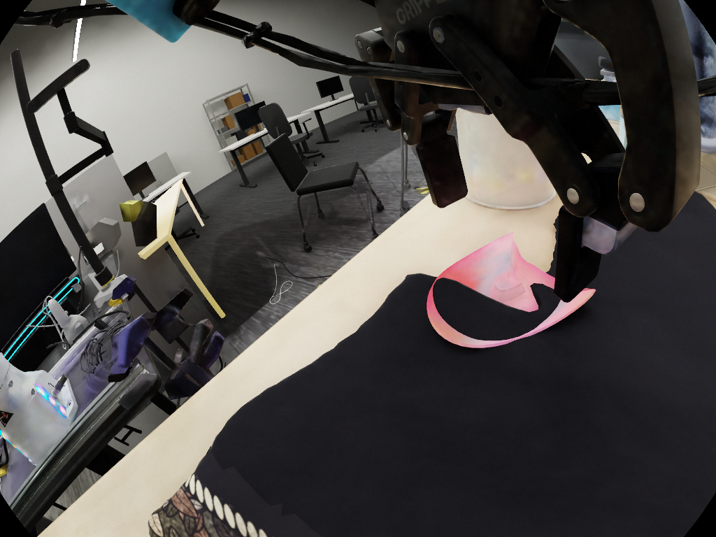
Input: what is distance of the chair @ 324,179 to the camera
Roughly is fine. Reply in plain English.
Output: The range from the camera to the chair @ 324,179 is 193 cm.
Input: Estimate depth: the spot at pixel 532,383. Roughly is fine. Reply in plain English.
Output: The spot at pixel 532,383 appears at a camera distance of 9 cm.
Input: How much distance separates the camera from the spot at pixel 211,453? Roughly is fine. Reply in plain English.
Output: The camera sees the spot at pixel 211,453 at a depth of 9 cm.
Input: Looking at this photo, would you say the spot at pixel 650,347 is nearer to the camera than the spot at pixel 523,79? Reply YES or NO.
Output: NO
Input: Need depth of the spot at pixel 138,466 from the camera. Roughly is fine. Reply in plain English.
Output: The spot at pixel 138,466 appears at a camera distance of 11 cm.
